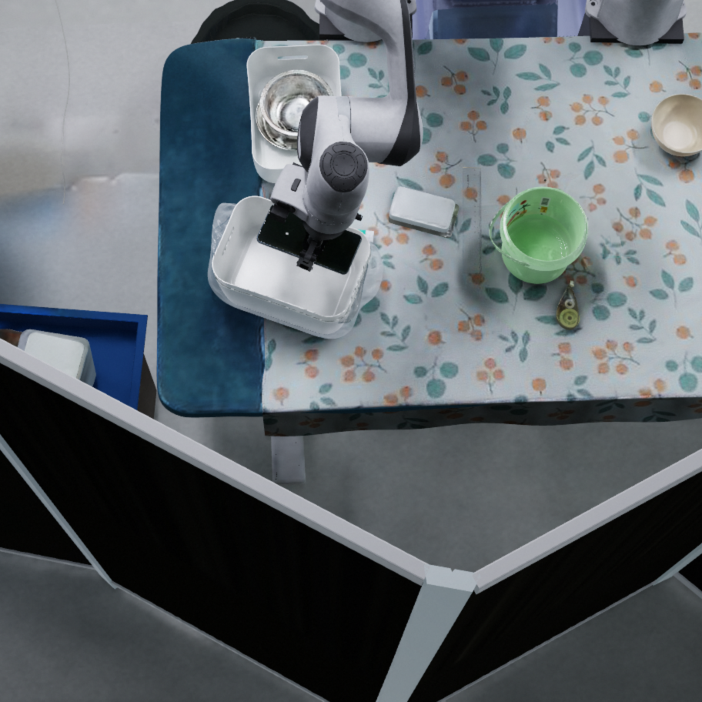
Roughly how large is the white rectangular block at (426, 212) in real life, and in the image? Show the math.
Actual size ≈ 11.6 cm
Edge pixels: (391, 203), (455, 220)
Size in the image = √((455 - 391)² + (220 - 203)²) = 66 px
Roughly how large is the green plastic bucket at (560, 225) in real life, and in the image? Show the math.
Actual size ≈ 16.7 cm
Edge pixels: (506, 266), (573, 198)
Size in the image = √((573 - 506)² + (266 - 198)²) = 95 px
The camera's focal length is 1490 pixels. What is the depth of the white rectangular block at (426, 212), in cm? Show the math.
Distance = focal length · actual size / size in the image = 1490 · 11.6 / 66 = 261.9 cm
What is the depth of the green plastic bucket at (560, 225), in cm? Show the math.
Distance = focal length · actual size / size in the image = 1490 · 16.7 / 95 = 261.9 cm
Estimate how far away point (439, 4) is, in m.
2.929
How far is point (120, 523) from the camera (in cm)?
213.8
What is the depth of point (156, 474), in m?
1.613
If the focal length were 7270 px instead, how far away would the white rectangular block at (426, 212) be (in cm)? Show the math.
Distance = focal length · actual size / size in the image = 7270 · 11.6 / 66 = 1277.8 cm
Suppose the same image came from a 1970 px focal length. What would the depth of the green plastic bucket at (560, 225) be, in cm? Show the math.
Distance = focal length · actual size / size in the image = 1970 · 16.7 / 95 = 346.3 cm
